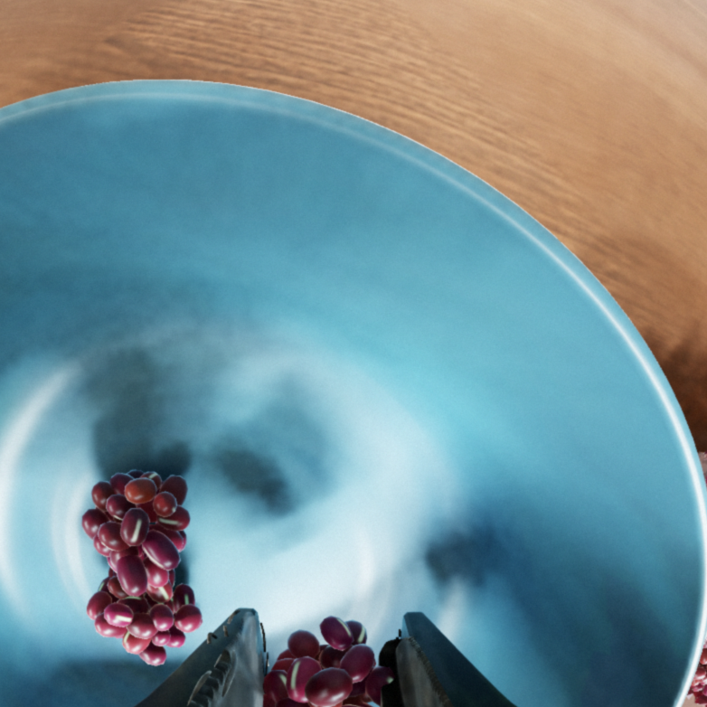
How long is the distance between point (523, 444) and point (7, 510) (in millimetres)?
125

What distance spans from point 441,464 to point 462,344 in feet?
0.136

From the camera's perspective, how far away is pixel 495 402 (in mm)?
73

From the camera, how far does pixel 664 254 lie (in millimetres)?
151

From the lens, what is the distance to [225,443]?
0.099 meters

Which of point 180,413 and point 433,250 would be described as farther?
point 180,413

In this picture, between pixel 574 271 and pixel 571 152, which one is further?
pixel 571 152

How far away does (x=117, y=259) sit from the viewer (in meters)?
0.071

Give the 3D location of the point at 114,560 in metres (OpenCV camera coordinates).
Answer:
(-0.049, 0.042, 0.078)

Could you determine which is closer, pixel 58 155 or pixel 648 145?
pixel 58 155

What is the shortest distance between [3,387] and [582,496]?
4.75 inches

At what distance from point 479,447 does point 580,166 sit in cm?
12.1

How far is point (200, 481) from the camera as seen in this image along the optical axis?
0.099 meters

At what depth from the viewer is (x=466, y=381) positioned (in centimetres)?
7.6

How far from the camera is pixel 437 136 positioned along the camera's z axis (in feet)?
0.465

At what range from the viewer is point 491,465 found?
0.289 feet

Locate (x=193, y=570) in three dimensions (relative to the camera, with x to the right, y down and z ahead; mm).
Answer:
(-39, 53, 100)

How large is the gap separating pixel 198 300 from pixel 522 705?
113 mm

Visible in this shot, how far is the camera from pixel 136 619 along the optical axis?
0.079m

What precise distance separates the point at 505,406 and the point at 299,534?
0.194 ft

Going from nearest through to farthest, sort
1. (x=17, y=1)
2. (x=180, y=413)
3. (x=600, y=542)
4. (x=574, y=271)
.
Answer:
(x=574, y=271), (x=600, y=542), (x=180, y=413), (x=17, y=1)

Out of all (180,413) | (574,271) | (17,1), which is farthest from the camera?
(17,1)

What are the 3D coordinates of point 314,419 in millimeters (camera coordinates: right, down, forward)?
(-9, 15, 102)
